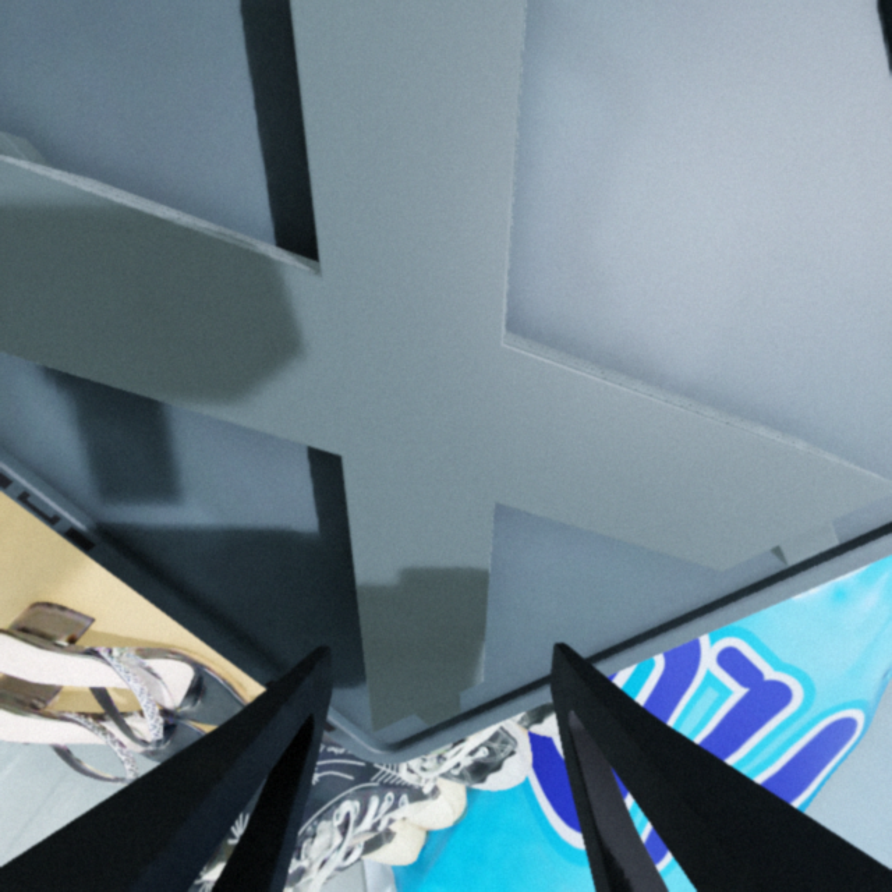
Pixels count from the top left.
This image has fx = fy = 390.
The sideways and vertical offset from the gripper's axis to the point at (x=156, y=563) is 9.4 centimetres left and 1.2 centimetres up.
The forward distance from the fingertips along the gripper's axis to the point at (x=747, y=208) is 1.4 centimetres.
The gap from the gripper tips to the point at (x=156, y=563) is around 9.9 centimetres.
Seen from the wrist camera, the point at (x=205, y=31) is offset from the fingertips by 4.6 centimetres left.
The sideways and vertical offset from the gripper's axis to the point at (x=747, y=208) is 7.0 centimetres right and 11.2 centimetres up.
